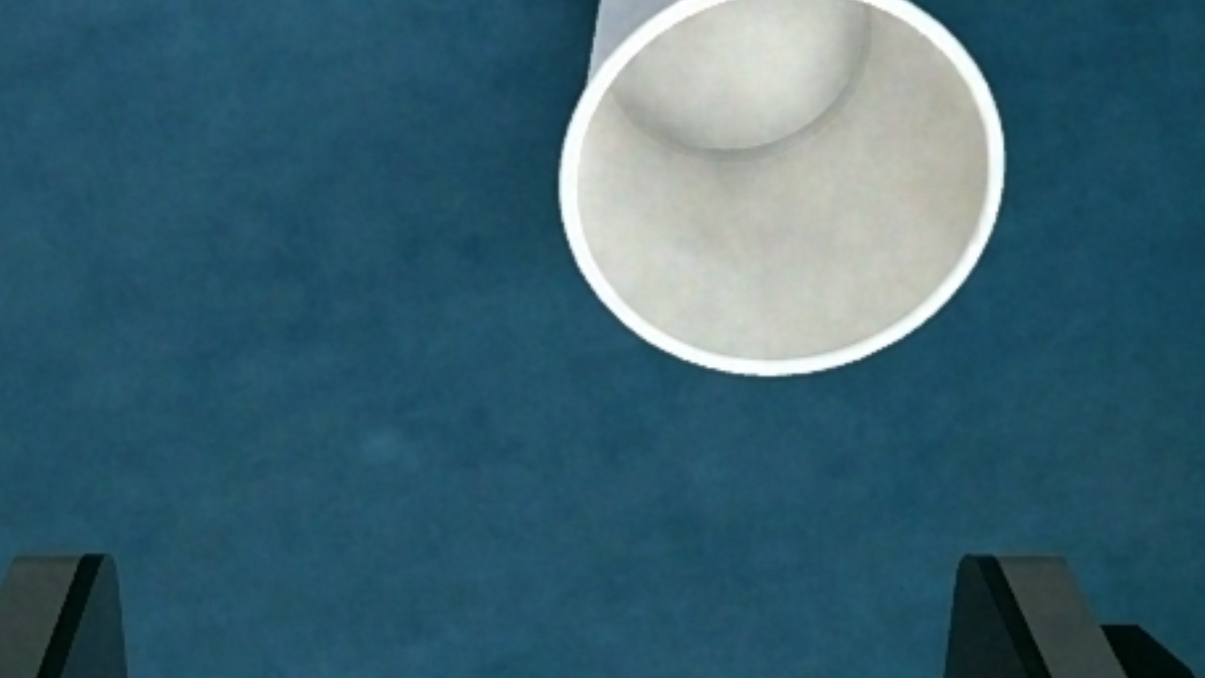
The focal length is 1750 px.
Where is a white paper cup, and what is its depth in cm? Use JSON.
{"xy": [748, 162], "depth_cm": 36.7}
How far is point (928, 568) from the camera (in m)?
0.423
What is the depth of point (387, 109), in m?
0.377
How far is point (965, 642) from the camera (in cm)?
13.2
